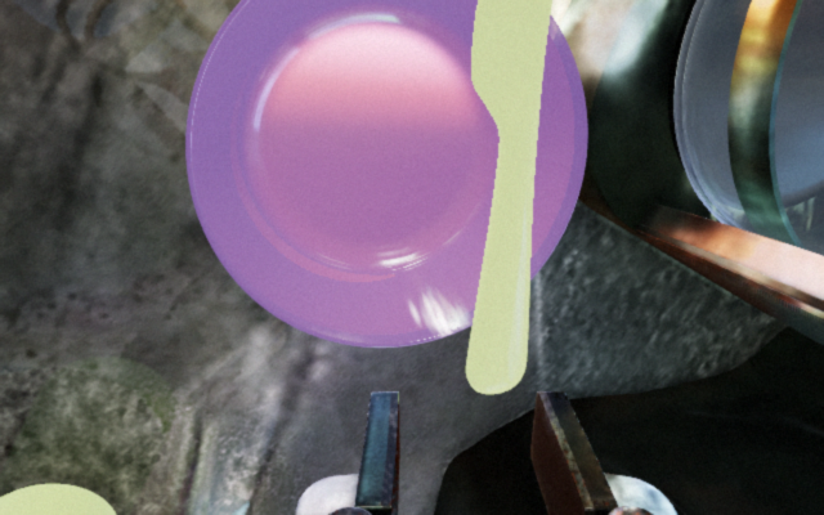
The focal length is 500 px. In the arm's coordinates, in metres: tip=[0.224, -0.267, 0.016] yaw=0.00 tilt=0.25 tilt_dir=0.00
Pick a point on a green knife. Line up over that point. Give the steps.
Green knife: at (518, 72)
Spot straight below the gripper: (384, 272)
Offset right in the picture ≈ 0.025 m
Offset up in the picture ≈ 0.086 m
Picture right, in the arm's axes = (cos(yaw), sin(yaw)) = (cos(0.00), sin(0.00)) = (1.000, 0.000)
Picture up, in the arm's axes = (-sin(yaw), cos(yaw)) = (0.000, 1.000)
Move = offset right * picture right + offset up * picture up = 0.025 * (1.000, 0.000) + 0.086 * (0.000, 1.000) = (0.025, 0.086) m
Target = tip + move = (0.224, -0.267) + (0.025, 0.086) = (0.249, -0.181) m
Length of the move = sqrt(0.025^2 + 0.086^2) = 0.090 m
Already lined up (within 0.02 m)? 0.090 >= 0.02, so no
